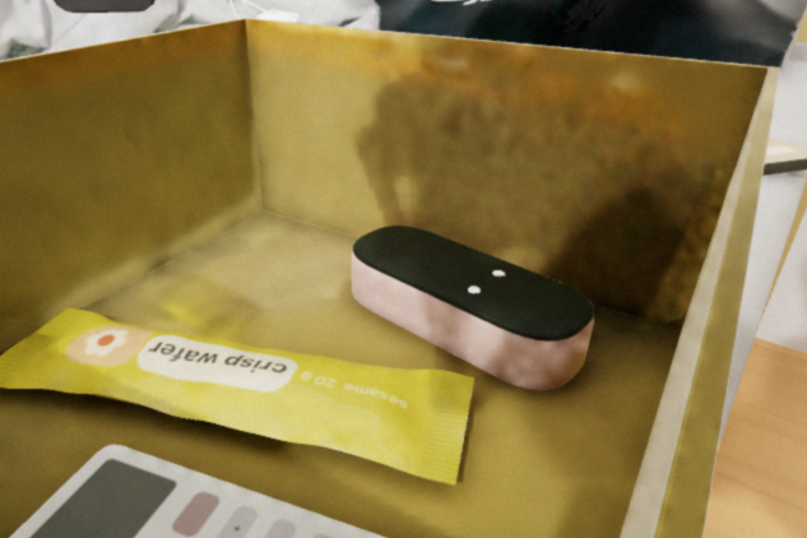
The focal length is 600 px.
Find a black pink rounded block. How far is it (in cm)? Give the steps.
Pixel: (408, 265)
Edges: (352, 261), (586, 352)
Size in the image = √((586 − 352)² + (352 − 261)²) = 251 px
True size ≈ 10.5 cm
Depth = focal length × true size ÷ size in the image = 600 × 10.5 ÷ 251 = 25.1 cm
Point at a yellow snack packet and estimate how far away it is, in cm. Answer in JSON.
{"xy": [244, 390], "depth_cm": 20.9}
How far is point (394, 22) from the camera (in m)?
0.95
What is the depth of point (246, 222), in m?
0.36
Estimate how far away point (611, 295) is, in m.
0.28
